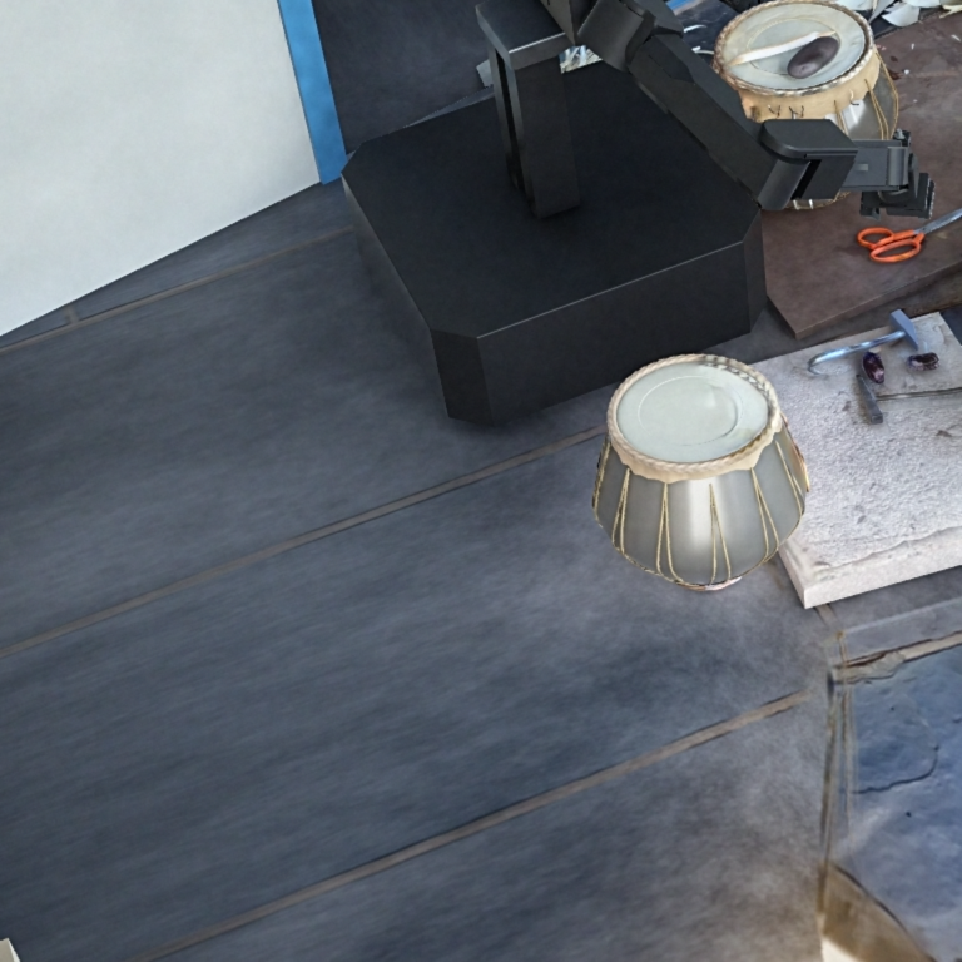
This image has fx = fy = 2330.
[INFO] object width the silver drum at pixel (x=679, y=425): 0.32 metres.
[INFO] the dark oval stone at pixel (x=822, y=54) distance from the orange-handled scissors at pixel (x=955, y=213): 0.40 metres.
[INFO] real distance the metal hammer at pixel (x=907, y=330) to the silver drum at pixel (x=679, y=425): 0.62 metres.
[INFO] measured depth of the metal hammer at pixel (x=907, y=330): 3.94 metres.
